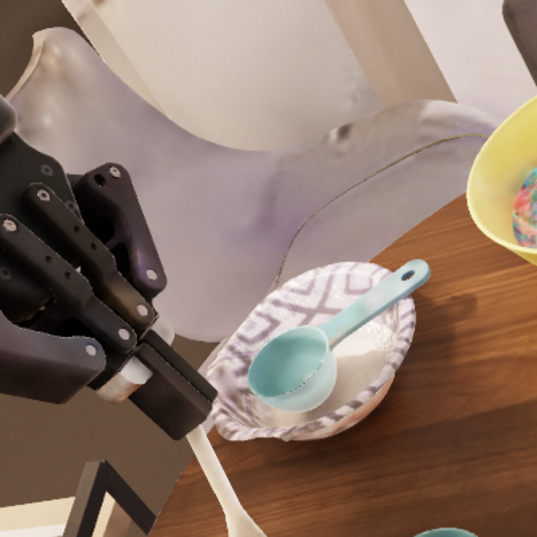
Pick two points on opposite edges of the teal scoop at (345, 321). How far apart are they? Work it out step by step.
Actual span: about 12.2 cm
Opposite edges: (265, 402), (400, 267)
Span in the image = sqrt((400 - 265)^2 + (402 - 267)^2) = 191 px
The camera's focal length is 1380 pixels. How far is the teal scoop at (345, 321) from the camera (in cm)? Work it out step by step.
Distance from the camera = focal length * actual span / span in the image = 1380 * 12.2 / 191 = 88.1 cm
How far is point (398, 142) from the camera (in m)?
2.235
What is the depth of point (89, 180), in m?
0.542
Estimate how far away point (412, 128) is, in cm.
224.9
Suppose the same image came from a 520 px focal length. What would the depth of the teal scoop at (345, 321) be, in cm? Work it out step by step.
Distance from the camera = focal length * actual span / span in the image = 520 * 12.2 / 191 = 33.2 cm
